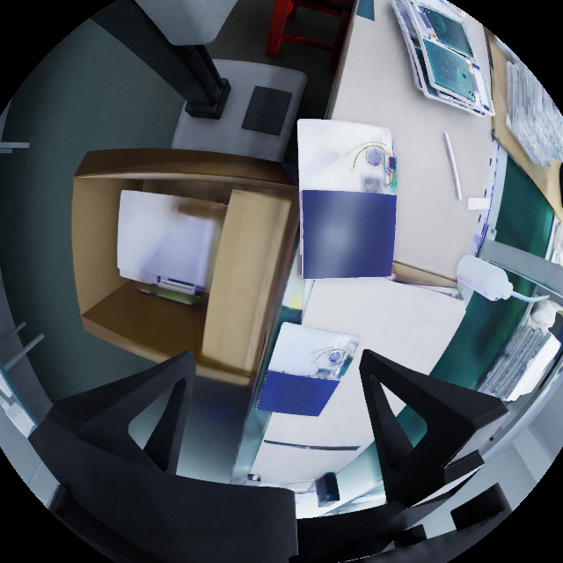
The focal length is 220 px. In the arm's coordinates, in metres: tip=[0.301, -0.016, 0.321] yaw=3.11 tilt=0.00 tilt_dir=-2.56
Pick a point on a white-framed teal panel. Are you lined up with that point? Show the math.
White-framed teal panel: at (435, 78)
Spot straight below the gripper: (277, 240)
Error right in the image ~ 0.239 m
Error up in the image ~ 0.298 m
Image right, in the arm's axes = (cos(yaw), sin(yaw)) = (cos(3.11), sin(3.11)) = (-1.000, 0.032)
Image up, in the arm's axes = (-sin(yaw), cos(yaw)) = (-0.032, -1.000)
Move = error right * image right + error up * image up = 0.239 * (-1.000, 0.032) + 0.298 * (-0.032, -1.000) = (-0.249, -0.290) m
New position = tip + move = (0.301, -0.016) + (-0.249, -0.290) = (0.052, -0.306) m
Distance to move = sqrt((-0.249)**2 + (-0.290)**2) = 0.382 m
Lined up (within 0.02 m)? 0.382 >= 0.02, so no
